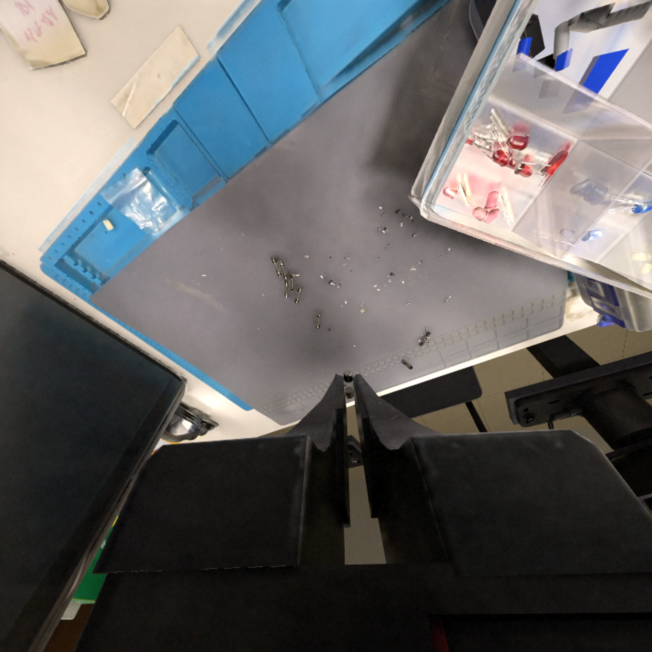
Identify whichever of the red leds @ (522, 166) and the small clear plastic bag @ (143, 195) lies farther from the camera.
The small clear plastic bag.
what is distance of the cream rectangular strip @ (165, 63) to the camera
15.5 cm.
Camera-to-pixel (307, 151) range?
17.3 cm.
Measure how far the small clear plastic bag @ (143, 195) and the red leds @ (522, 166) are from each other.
24.6 cm.
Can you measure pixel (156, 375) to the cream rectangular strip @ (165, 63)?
29.8 cm.
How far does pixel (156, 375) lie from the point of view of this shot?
31.2 cm.
